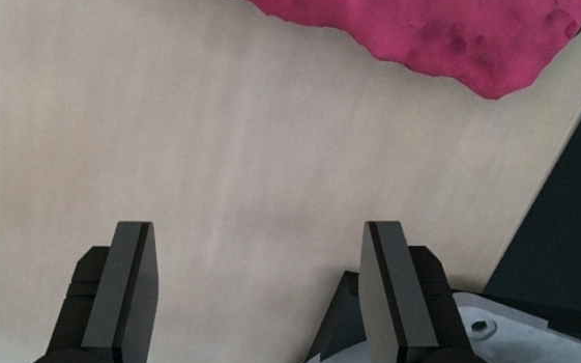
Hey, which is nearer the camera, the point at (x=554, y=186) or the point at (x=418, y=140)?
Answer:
The point at (x=418, y=140).
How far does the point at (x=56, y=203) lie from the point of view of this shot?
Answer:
33.5cm.
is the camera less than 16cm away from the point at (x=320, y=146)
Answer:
No.
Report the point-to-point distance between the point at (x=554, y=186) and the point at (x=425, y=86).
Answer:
82.2cm.
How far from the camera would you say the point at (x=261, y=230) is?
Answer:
35.6cm.
